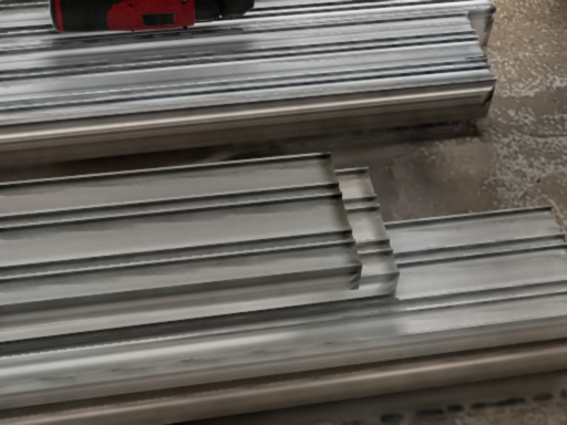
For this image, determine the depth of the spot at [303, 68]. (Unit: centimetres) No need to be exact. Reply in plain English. It's about 90 cm away.
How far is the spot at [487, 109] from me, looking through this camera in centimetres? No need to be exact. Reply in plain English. Depth: 93 cm.
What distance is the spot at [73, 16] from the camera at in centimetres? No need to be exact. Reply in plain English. 89 cm.
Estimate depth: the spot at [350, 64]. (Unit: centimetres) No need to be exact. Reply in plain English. About 91 cm from the camera.
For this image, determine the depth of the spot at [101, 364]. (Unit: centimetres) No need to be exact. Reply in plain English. Approximately 70 cm.
